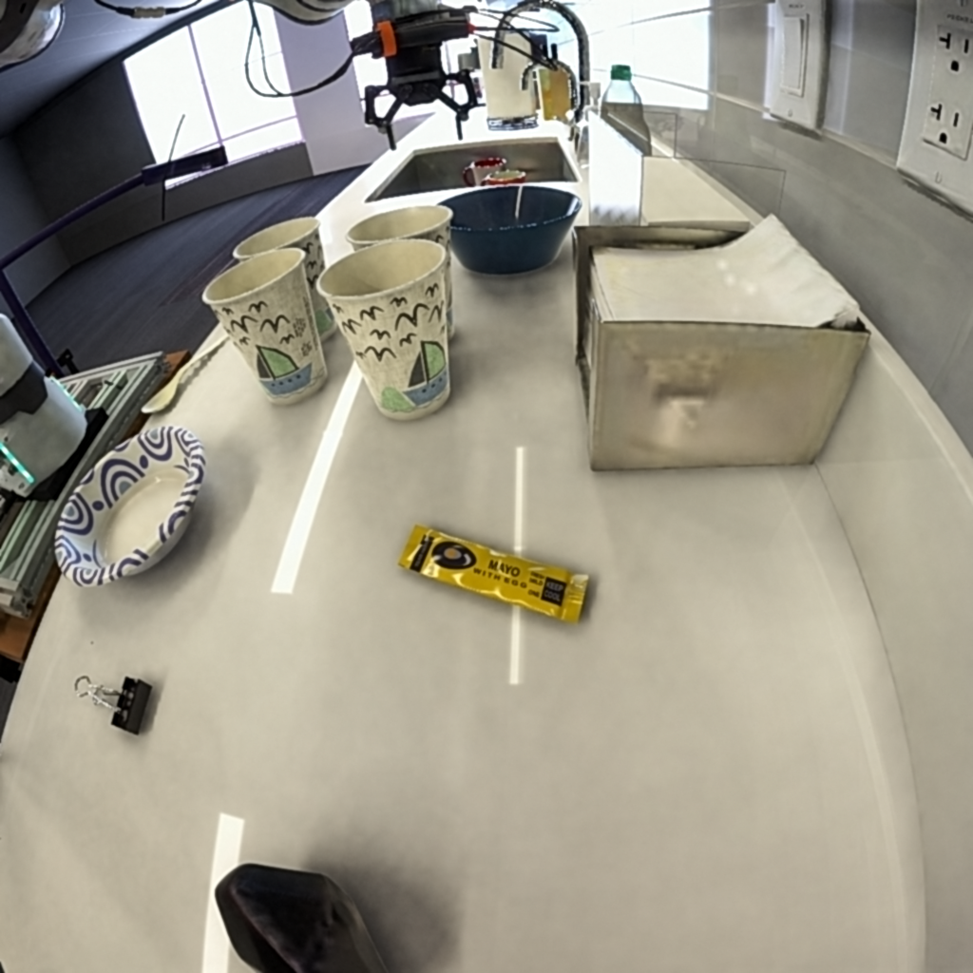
The yellow condiment packet located at (440, 554): how long? Roughly is fine. Tell me briefly. Estimated 4 inches.
How far into the scene is the metal napkin holder located at (789, 380), counting from the camera? Roughly is fine. Tell me briefly. Roughly 9 inches from the viewpoint.
Estimate how far from the lens the yellow condiment packet located at (440, 554) is. Roughly is fine. Tell me briefly. It's roughly 11 inches from the lens.
